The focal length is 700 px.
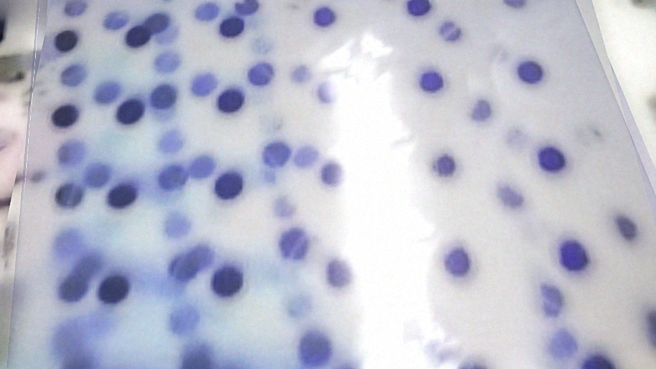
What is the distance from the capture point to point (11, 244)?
0.32m

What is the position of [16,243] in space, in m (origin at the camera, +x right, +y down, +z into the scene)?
(-0.141, 0.027, 0.319)

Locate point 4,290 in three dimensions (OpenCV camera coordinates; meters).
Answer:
(-0.142, 0.046, 0.308)

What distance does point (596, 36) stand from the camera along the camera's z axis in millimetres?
353

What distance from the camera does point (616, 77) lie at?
1.127ft

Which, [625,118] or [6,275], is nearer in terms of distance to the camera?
[6,275]

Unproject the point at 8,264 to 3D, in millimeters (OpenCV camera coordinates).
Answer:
(-143, 36, 314)

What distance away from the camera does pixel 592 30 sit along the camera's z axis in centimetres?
35.5

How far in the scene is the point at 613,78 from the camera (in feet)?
1.12

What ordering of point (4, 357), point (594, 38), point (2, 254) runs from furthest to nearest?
point (594, 38), point (2, 254), point (4, 357)

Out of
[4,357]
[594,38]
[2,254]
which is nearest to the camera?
[4,357]

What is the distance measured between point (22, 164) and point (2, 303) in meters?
0.07

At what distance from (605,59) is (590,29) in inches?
0.77

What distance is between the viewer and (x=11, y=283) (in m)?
0.31

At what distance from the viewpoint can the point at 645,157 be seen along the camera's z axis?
32.2 centimetres

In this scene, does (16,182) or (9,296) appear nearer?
(9,296)

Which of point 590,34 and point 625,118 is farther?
point 590,34

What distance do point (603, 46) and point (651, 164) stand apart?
68 mm

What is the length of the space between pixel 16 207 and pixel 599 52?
11.47 inches

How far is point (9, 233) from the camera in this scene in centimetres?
32.1

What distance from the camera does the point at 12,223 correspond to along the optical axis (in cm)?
32.4

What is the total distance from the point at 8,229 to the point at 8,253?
0.040 feet
